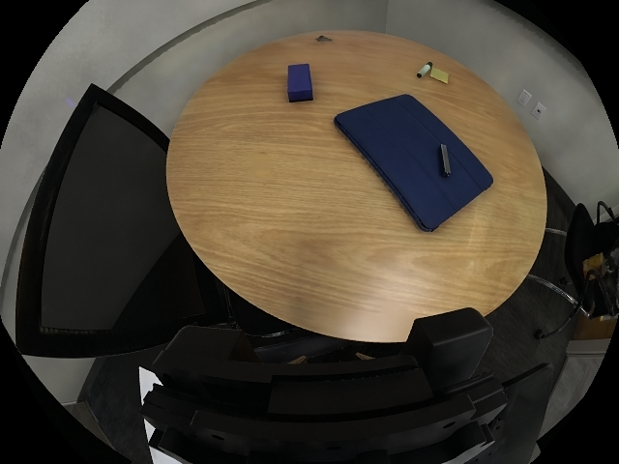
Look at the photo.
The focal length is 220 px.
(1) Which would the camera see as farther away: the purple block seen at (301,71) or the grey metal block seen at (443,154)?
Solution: Probably the purple block.
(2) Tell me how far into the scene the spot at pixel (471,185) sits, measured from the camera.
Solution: It's 29 cm away.
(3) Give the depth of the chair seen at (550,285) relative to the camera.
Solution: Maybe 57 cm.
